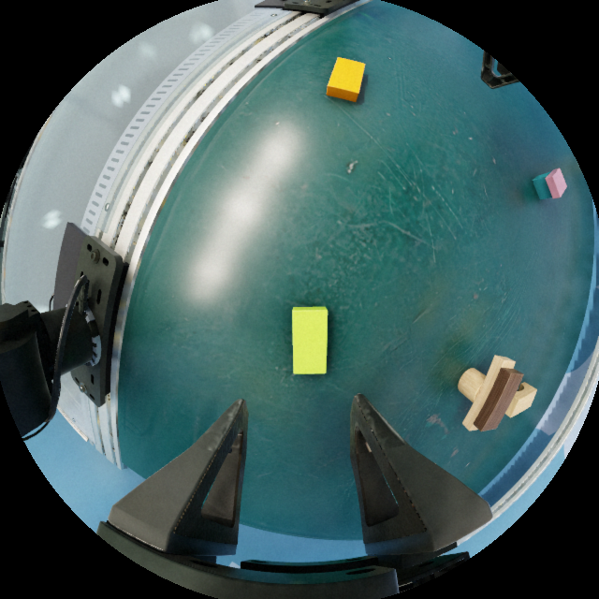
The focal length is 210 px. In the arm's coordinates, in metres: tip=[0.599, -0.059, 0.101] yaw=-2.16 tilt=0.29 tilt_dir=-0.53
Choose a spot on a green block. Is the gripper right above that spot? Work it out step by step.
Green block: at (303, 321)
Where the gripper would land: (299, 359)
Offset right in the picture ≈ 0.004 m
Offset up in the picture ≈ 0.029 m
Picture right, in the arm's axes = (cos(yaw), sin(yaw)) = (cos(-2.16), sin(-2.16)) = (-0.556, -0.831)
Picture up, in the arm's axes = (-sin(yaw), cos(yaw)) = (0.831, -0.556)
Move = offset right × picture right + offset up × picture up = 0.004 × (-0.556, -0.831) + 0.029 × (0.831, -0.556) = (0.022, -0.019) m
New position = tip + move = (0.599, -0.059) + (0.022, -0.019) = (0.621, -0.078) m
Length of the move = √(0.022² + (-0.019)²) = 0.029 m
Lined up (within 0.02 m)? 0.029 ≥ 0.02, so no
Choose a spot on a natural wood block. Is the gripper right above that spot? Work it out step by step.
Natural wood block: at (485, 391)
Where the gripper would land: (299, 359)
Offset right in the picture ≈ 0.169 m
Offset up in the picture ≈ -0.039 m
Picture right, in the arm's axes = (cos(yaw), sin(yaw)) = (cos(-2.16), sin(-2.16)) = (-0.556, -0.831)
Picture up, in the arm's axes = (-sin(yaw), cos(yaw)) = (0.831, -0.556)
Move = offset right × picture right + offset up × picture up = 0.169 × (-0.556, -0.831) + (-0.039) × (0.831, -0.556) = (-0.126, -0.119) m
New position = tip + move = (0.599, -0.059) + (-0.126, -0.119) = (0.473, -0.178) m
Length of the move = √((-0.126)² + (-0.119)²) = 0.173 m
Lined up (within 0.02 m)? 0.173 ≥ 0.02, so no
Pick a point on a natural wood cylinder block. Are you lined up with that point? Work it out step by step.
Natural wood cylinder block: at (465, 384)
Where the gripper would land: (299, 359)
Offset right in the picture ≈ 0.165 m
Offset up in the picture ≈ -0.043 m
Picture right, in the arm's axes = (cos(yaw), sin(yaw)) = (cos(-2.16), sin(-2.16)) = (-0.556, -0.831)
Picture up, in the arm's axes = (-sin(yaw), cos(yaw)) = (0.831, -0.556)
Move = offset right × picture right + offset up × picture up = 0.165 × (-0.556, -0.831) + (-0.043) × (0.831, -0.556) = (-0.127, -0.113) m
New position = tip + move = (0.599, -0.059) + (-0.127, -0.113) = (0.472, -0.172) m
Length of the move = √((-0.127)² + (-0.113)²) = 0.170 m
Lined up (within 0.02 m)? 0.170 ≥ 0.02, so no
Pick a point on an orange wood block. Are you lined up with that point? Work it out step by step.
Orange wood block: at (340, 85)
Where the gripper would land: (299, 359)
Offset right in the picture ≈ 0.039 m
Offset up in the picture ≈ 0.232 m
Picture right, in the arm's axes = (cos(yaw), sin(yaw)) = (cos(-2.16), sin(-2.16)) = (-0.556, -0.831)
Picture up, in the arm's axes = (-sin(yaw), cos(yaw)) = (0.831, -0.556)
Move = offset right × picture right + offset up × picture up = 0.039 × (-0.556, -0.831) + 0.232 × (0.831, -0.556) = (0.171, -0.161) m
New position = tip + move = (0.599, -0.059) + (0.171, -0.161) = (0.770, -0.220) m
Length of the move = √(0.171² + (-0.161)²) = 0.235 m
Lined up (within 0.02 m)? 0.235 ≥ 0.02, so no
